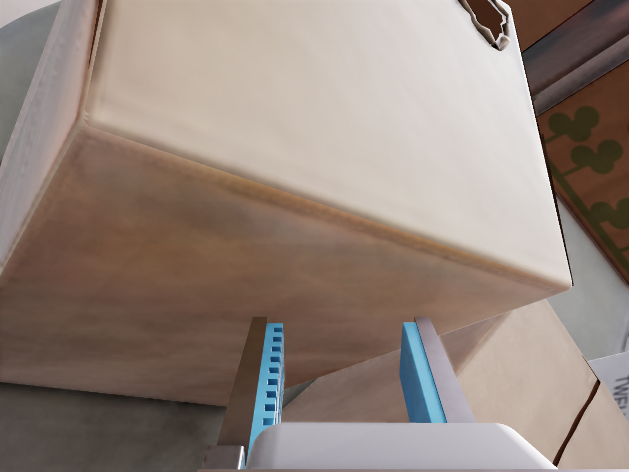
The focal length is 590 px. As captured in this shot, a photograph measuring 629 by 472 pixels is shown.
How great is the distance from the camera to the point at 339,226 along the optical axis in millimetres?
130

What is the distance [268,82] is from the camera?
0.126 metres

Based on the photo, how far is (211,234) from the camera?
0.133m

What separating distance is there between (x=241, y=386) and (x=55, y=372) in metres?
0.159

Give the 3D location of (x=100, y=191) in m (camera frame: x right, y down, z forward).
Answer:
(-0.042, -0.009, 0.115)

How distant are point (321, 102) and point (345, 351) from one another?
0.115 metres

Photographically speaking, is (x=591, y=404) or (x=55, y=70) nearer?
(x=55, y=70)

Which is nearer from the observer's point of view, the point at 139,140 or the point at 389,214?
the point at 139,140

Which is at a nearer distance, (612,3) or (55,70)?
(55,70)

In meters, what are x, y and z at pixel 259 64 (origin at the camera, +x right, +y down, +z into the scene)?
(-0.012, -0.037, 0.127)

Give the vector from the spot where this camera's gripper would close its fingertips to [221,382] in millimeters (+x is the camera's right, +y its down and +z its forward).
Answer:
(-48, 38, 119)

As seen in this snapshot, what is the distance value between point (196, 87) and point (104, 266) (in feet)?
0.190

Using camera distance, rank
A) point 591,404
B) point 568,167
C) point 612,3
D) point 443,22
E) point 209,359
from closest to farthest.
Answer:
point 443,22, point 209,359, point 591,404, point 612,3, point 568,167

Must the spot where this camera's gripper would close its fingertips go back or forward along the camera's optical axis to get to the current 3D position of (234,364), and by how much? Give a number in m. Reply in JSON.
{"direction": "forward", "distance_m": 0.090}

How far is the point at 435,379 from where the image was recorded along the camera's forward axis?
11.9cm

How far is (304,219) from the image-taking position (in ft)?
0.416

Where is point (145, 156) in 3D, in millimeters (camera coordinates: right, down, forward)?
(-30, -14, 105)

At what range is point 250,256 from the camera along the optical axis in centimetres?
14.4

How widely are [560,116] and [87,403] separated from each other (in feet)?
1.642

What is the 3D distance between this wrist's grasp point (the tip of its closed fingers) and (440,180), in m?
0.049

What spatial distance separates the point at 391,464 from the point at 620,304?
656mm

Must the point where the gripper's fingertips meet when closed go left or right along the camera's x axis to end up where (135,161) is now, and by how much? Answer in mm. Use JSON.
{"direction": "left", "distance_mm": 39}

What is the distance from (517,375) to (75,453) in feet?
0.649

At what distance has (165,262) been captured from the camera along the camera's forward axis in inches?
5.75

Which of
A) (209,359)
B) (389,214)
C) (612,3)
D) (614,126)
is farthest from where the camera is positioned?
(614,126)

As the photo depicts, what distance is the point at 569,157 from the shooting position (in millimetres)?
594

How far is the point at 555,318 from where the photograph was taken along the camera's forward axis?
0.270 m
